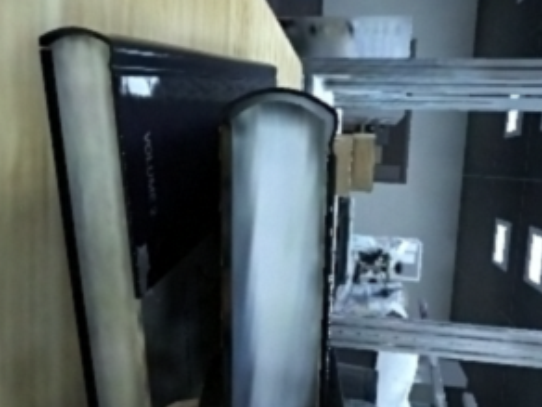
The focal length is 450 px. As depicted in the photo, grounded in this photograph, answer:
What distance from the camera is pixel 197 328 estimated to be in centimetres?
24.8

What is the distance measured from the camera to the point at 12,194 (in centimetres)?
15.5

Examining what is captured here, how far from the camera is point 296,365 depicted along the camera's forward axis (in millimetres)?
133

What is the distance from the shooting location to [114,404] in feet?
0.67

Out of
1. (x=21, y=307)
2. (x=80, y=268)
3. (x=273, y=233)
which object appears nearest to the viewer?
(x=273, y=233)

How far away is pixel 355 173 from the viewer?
1.56 meters

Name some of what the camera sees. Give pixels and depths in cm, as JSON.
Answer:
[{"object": "carton", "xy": [359, 153], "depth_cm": 153.5}]

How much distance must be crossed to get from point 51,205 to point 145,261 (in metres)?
0.04

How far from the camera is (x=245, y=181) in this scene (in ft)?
0.41

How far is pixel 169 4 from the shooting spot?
26.3cm

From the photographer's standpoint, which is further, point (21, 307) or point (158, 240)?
point (158, 240)

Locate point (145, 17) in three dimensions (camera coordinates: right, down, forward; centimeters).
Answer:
(-6.4, -9.4, 23.7)

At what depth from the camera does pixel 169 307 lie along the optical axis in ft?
0.69

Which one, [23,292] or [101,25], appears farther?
[101,25]

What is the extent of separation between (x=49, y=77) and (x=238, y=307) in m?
0.11

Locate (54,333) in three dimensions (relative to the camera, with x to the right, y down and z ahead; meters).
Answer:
(-0.085, 0.051, 0.179)

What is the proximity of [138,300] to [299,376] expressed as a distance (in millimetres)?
80

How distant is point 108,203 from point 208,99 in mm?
98
